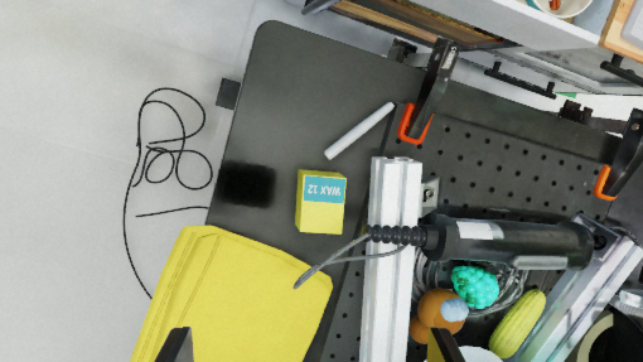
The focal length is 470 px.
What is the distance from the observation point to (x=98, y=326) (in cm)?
120.5

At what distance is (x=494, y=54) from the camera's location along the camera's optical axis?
3.490 feet

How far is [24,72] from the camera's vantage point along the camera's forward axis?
1044mm

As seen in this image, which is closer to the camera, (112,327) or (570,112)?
(570,112)

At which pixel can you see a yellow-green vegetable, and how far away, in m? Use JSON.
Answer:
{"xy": [511, 338], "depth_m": 0.553}

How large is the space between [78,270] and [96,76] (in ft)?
1.581

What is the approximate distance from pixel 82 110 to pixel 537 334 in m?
1.029

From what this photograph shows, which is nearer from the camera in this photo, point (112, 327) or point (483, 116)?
point (483, 116)

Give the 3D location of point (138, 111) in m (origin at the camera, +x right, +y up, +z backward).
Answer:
(-0.440, 0.166, -1.118)

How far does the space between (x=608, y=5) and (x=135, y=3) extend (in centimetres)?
93.6

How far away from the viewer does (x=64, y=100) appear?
1.076 meters

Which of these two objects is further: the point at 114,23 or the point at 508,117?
the point at 114,23

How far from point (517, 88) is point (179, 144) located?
93.6cm

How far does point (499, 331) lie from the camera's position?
564 mm

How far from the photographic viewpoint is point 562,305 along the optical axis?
0.563 meters

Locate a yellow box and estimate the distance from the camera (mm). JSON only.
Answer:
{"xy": [318, 194], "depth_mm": 475}

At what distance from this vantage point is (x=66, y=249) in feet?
3.759

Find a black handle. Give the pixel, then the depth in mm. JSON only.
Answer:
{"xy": [522, 77], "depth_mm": 1220}

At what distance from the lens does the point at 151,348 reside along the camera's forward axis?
0.496m

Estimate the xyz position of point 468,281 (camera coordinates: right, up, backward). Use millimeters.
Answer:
(158, -108, -511)

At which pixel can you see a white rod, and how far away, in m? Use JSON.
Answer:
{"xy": [367, 122], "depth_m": 0.490}
